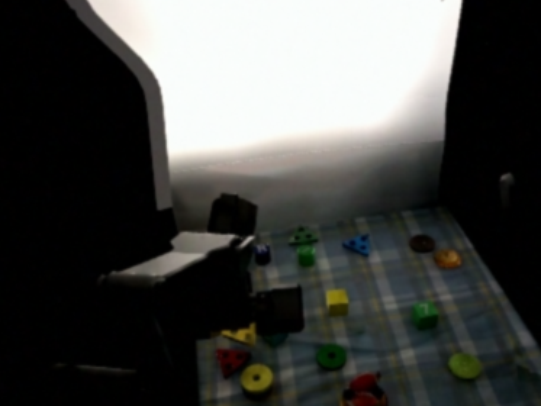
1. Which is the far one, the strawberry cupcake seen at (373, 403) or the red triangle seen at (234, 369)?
the red triangle
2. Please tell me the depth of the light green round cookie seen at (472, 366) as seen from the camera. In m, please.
around 0.822 metres
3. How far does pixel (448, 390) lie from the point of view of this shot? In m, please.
around 0.800 metres
